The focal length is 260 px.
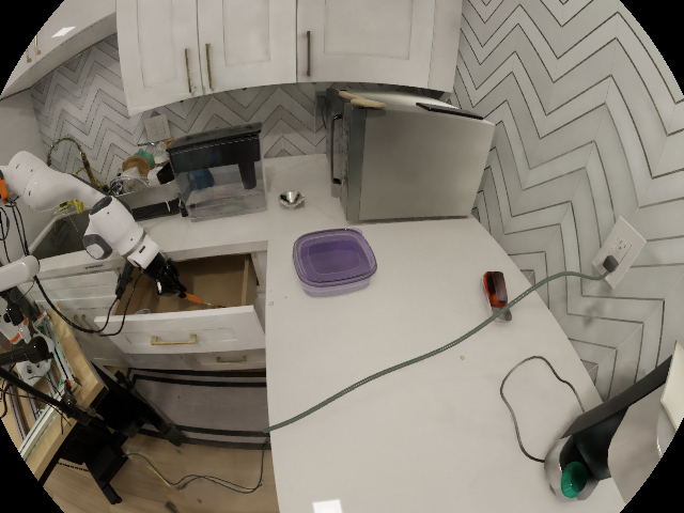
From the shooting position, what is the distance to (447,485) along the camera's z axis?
26.0 cm

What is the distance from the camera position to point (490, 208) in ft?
2.354

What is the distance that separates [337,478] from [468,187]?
0.766 metres

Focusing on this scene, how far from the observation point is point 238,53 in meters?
0.578

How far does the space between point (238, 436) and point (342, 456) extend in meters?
1.037

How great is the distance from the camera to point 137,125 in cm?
84.9

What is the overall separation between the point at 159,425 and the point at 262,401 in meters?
0.566

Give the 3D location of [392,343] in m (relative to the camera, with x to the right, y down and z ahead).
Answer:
(0.094, 0.162, 0.460)

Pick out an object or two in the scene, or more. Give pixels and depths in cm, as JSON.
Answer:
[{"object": "cabinet door", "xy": [151, 59], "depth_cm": 49.4}, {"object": "dispenser lid", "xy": [219, 133], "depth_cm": 62.5}, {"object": "clear container", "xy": [199, 176], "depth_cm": 64.5}, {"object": "purple lid", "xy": [330, 263], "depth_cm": 52.8}]

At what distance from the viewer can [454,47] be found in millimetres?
647

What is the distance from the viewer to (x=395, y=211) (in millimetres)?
711

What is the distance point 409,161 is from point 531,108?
37.0cm

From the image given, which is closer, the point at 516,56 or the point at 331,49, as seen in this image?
the point at 516,56

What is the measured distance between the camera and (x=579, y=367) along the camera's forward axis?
14.85 inches

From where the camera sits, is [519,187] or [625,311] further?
[519,187]

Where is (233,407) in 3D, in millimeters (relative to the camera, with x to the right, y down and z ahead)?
(-560, 781, 1108)

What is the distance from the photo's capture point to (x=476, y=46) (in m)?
0.567

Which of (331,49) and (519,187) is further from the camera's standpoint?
(331,49)
